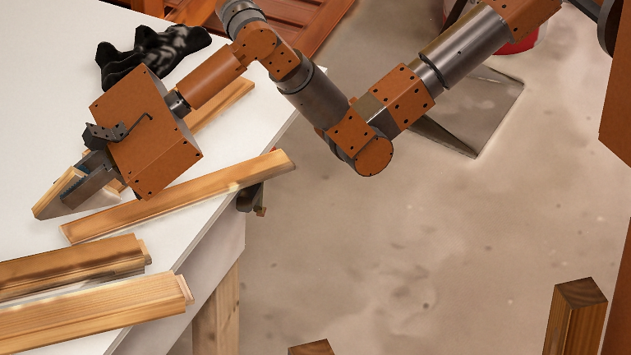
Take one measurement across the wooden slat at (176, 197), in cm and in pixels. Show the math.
True size ≈ 32.0 cm
Opposite edges: (63, 238), (290, 158)
Size in pixels = √((290 − 63)² + (238 − 158)²) = 241 px
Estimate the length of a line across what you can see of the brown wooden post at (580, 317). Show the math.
True size ≈ 6.1 cm
Opposite edges: (549, 312), (603, 322)
Size in pixels = √((603 − 549)² + (322 − 312)²) = 55 px
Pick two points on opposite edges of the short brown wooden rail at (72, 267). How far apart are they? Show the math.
True size ≈ 5.2 cm
Opposite edges: (68, 247), (77, 288)
Size in pixels = √((77 − 68)² + (288 − 247)²) = 42 px
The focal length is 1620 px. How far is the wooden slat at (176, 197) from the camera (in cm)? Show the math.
Distance = focal length × true size / size in pixels = 1620 × 32.0 / 241 = 215.1 cm
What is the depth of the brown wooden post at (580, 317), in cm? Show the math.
Distance = focal length × true size / size in pixels = 1620 × 6.1 / 55 = 179.7 cm
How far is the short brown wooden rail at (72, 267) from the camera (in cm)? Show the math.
Distance = focal length × true size / size in pixels = 1620 × 5.2 / 42 = 200.6 cm
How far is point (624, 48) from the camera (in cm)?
199.3
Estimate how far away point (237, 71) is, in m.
1.909
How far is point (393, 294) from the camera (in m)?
3.198
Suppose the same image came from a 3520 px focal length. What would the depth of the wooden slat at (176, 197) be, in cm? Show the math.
Distance = focal length × true size / size in pixels = 3520 × 32.0 / 241 = 467.4 cm
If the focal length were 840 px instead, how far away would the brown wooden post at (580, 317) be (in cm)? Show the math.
Distance = focal length × true size / size in pixels = 840 × 6.1 / 55 = 93.2 cm
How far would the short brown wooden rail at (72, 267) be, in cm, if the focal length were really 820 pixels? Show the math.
Distance = focal length × true size / size in pixels = 820 × 5.2 / 42 = 101.5 cm
